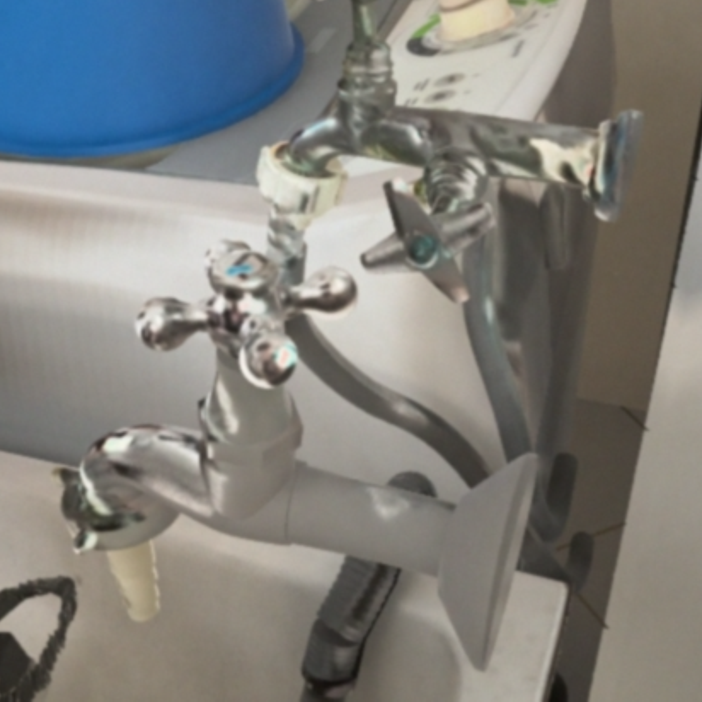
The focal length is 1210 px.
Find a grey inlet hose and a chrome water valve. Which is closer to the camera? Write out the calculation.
Grey inlet hose: pixel (304, 327), depth ≈ 56.6 cm
Chrome water valve: pixel (561, 161), depth ≈ 44.5 cm
Depths: 44.5 < 56.6
Closer to the camera: chrome water valve
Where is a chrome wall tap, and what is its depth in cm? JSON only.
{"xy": [142, 472], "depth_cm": 31.8}
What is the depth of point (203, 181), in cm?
77.2
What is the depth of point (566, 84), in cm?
79.9
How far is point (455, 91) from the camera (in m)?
0.80
